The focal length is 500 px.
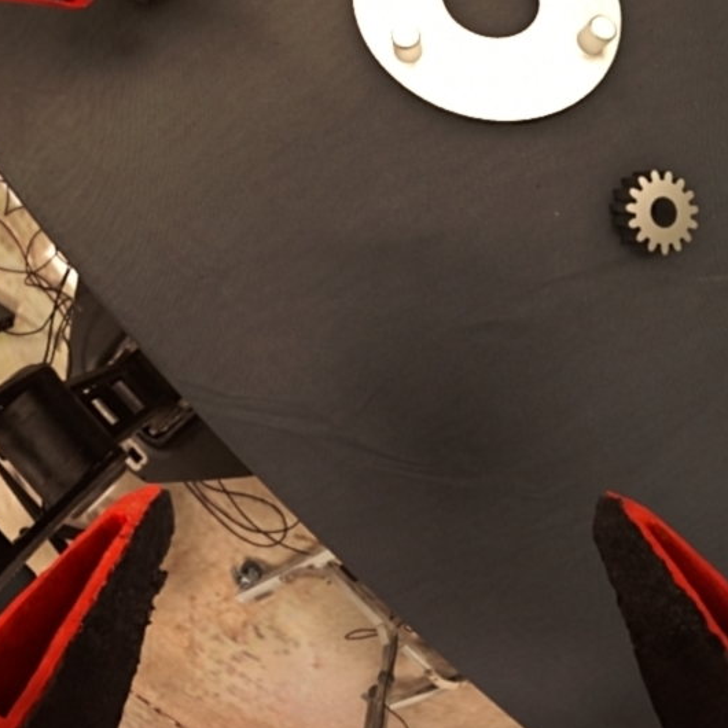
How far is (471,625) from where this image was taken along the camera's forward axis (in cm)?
33.7

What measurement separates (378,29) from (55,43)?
209mm

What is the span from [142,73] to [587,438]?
1.116ft

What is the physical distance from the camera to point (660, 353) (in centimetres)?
25.7

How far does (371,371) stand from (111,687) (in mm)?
235

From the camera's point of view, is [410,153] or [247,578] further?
[247,578]

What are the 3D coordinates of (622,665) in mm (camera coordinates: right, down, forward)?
(228, 251, 337)

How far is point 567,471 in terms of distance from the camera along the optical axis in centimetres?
28.8

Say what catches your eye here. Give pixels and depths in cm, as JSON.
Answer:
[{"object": "gear", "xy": [638, 199], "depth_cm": 21.1}]

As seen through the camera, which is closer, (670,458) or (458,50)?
(458,50)

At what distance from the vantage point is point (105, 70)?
242 millimetres

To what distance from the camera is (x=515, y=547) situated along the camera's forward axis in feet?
1.016

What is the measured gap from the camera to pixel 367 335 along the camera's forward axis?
0.277m

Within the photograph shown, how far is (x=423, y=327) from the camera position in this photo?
0.892 feet

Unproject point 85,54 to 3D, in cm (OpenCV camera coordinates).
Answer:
(-16.8, -19.8, 23.9)

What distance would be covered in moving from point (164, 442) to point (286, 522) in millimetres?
548

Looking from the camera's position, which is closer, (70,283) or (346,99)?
(346,99)

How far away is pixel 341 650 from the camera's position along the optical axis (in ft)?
5.208
